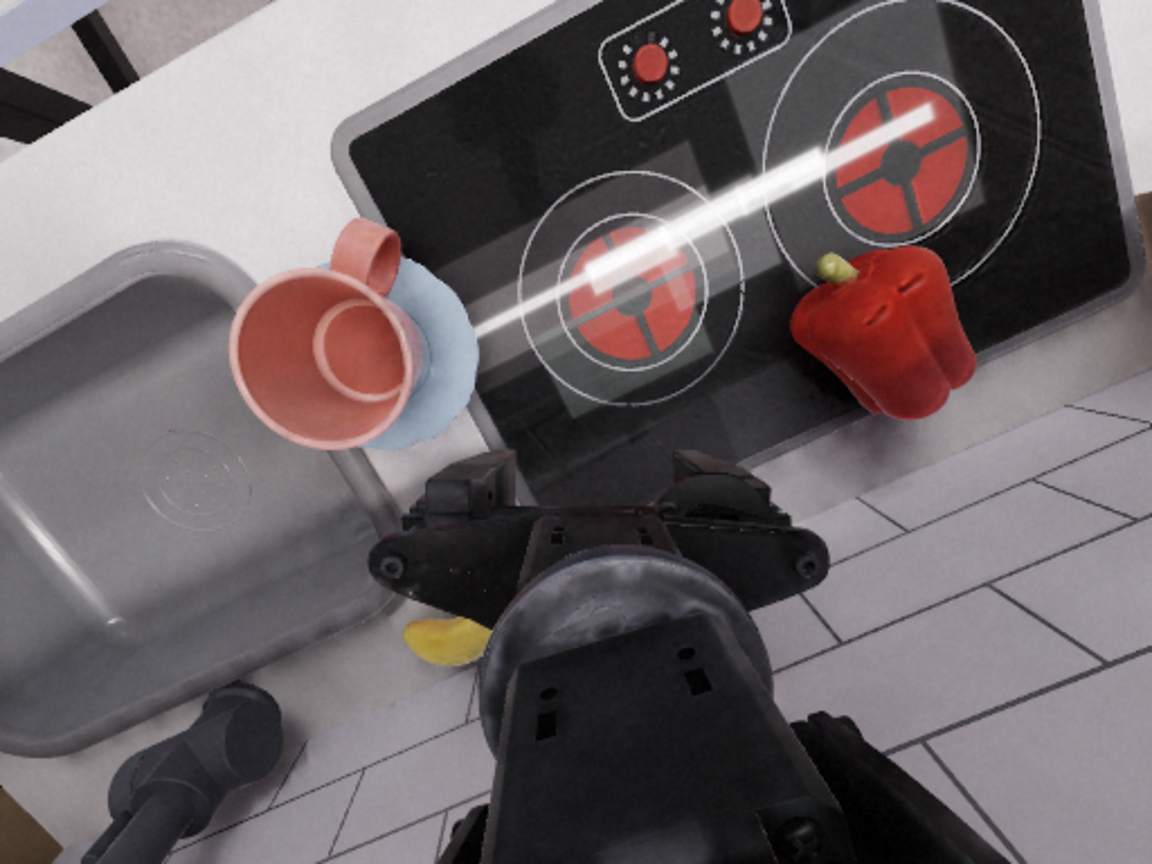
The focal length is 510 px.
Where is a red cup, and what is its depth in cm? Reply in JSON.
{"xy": [300, 336], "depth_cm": 18.9}
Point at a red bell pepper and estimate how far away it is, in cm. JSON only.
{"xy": [878, 352], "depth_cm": 16.9}
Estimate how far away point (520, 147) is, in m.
0.189
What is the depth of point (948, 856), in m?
0.034
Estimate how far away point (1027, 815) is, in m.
0.108
